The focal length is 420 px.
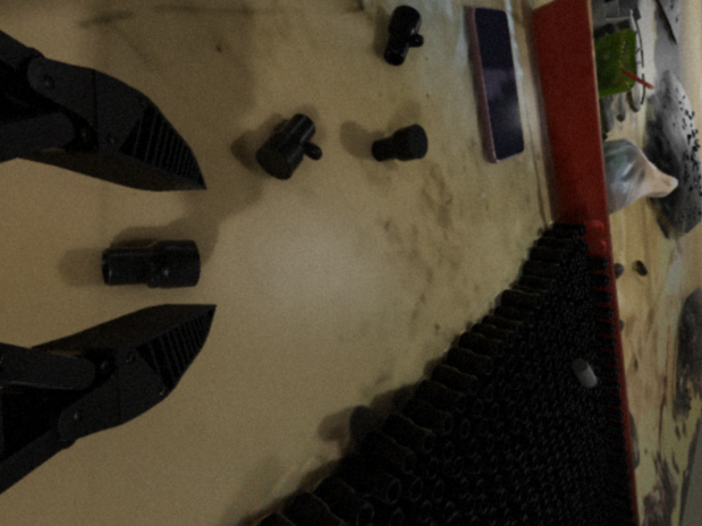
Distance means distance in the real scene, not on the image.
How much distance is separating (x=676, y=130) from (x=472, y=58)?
3.342 feet

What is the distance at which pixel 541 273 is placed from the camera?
54.1cm

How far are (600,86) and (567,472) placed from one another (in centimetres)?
56.5

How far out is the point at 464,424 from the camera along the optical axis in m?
0.385

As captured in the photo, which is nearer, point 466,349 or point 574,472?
point 466,349

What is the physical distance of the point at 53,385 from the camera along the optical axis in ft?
0.315

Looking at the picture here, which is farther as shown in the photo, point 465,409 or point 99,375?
point 465,409

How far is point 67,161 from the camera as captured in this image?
12.6 centimetres

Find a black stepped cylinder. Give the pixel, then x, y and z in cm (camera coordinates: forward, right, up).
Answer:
[147,270], at (20.1, -9.7, -0.4)

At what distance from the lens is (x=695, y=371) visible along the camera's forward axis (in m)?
1.561

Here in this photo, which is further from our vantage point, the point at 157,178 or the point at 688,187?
the point at 688,187

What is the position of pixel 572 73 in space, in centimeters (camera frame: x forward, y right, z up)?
(55.7, 29.6, 25.4)

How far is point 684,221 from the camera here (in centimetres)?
133.8

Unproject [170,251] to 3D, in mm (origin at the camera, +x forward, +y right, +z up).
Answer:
(212, -91, 6)

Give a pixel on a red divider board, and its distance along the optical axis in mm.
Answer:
(578, 198), 612 mm

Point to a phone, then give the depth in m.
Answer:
(489, 22), 0.462 m

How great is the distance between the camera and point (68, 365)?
100 mm

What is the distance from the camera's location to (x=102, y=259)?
0.683 feet

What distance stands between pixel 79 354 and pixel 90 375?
0.035ft

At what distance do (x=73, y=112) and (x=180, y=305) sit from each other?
0.293 ft
